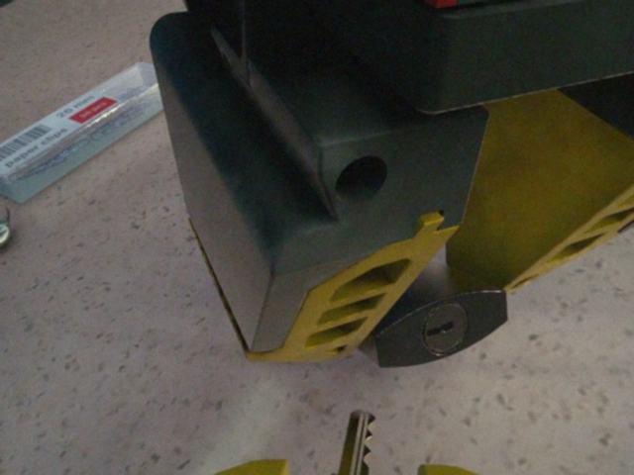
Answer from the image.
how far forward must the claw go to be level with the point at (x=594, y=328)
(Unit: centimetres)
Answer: Roughly 9.4 centimetres ahead of the tips.
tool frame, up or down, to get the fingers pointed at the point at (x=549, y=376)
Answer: For pointing at the point at (x=549, y=376), the required vertical shift in the tool frame is down.
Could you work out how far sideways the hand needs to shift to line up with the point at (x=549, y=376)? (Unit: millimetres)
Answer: About 62 millimetres right.
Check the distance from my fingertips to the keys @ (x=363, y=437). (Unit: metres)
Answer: My estimate: 0.014 metres.
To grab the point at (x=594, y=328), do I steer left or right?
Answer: That's right.
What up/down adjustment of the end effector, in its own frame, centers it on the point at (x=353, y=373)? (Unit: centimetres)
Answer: For the arm to point straight at the point at (x=353, y=373), its up/down shift in the gripper's frame is 3.6 centimetres down.
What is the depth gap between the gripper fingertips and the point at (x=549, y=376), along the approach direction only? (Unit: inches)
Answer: Roughly 3.1 inches.
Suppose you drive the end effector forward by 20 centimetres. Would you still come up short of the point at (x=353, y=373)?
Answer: No
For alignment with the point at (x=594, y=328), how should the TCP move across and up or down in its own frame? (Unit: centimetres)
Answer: The gripper should go 8.0 centimetres right and 2.1 centimetres down.
